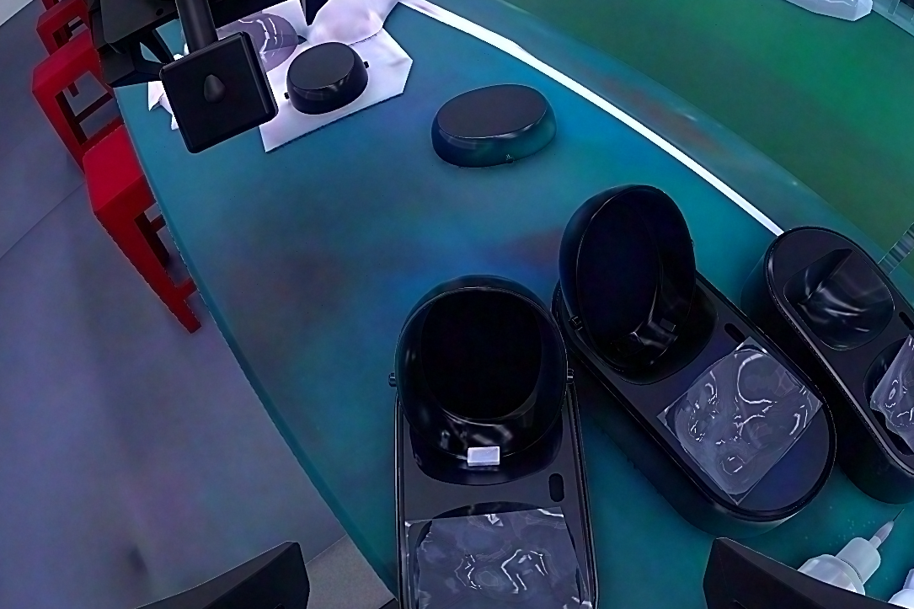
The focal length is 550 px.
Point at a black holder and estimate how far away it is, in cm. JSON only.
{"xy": [498, 570], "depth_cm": 23.6}
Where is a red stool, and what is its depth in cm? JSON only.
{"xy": [113, 172], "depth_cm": 90.1}
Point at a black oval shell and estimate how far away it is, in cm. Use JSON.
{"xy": [451, 389], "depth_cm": 26.7}
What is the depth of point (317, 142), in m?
0.411
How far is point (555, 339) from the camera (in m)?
0.239
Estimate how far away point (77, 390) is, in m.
1.186
